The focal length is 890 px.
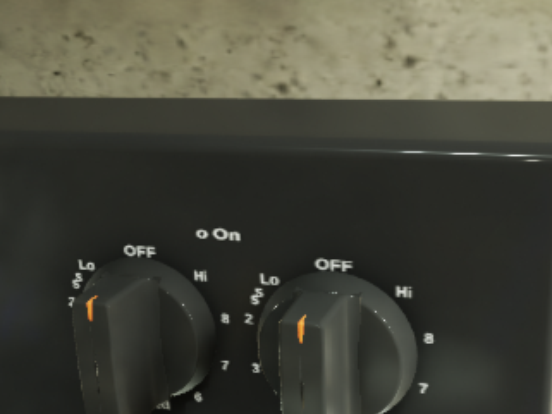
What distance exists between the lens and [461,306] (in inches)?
11.23

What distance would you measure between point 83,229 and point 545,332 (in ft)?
0.54

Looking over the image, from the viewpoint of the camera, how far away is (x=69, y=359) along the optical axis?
0.34 metres

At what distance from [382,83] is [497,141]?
0.12 meters

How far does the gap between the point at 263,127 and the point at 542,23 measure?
0.419ft

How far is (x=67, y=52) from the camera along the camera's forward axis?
42.9cm

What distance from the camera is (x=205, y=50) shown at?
0.41 meters

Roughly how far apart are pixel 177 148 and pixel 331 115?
5.3cm

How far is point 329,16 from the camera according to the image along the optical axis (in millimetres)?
380

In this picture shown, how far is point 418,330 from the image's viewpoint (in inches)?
11.52

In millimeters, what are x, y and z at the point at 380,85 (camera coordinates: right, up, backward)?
(45, 52, -388)

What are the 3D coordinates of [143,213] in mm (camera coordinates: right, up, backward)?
(-47, -3, -314)

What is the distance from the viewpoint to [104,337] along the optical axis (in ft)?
0.94

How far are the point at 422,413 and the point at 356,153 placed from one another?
92mm

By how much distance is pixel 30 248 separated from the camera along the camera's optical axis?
1.099 feet

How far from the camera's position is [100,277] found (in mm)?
315

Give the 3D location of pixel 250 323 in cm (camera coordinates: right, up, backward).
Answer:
(-0.9, -4.2, -31.3)
